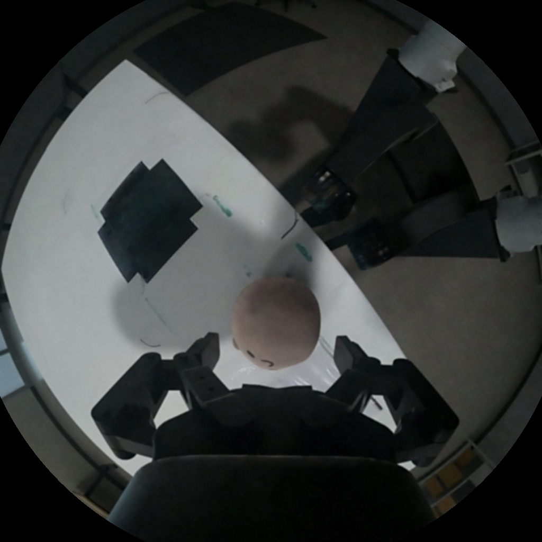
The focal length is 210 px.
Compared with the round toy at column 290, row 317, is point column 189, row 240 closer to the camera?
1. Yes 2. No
2

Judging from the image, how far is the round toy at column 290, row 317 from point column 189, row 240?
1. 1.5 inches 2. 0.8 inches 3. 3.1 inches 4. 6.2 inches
4

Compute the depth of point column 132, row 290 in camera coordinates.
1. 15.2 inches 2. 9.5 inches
2

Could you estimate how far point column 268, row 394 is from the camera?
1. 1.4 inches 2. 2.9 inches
2

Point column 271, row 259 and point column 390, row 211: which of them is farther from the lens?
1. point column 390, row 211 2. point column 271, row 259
1

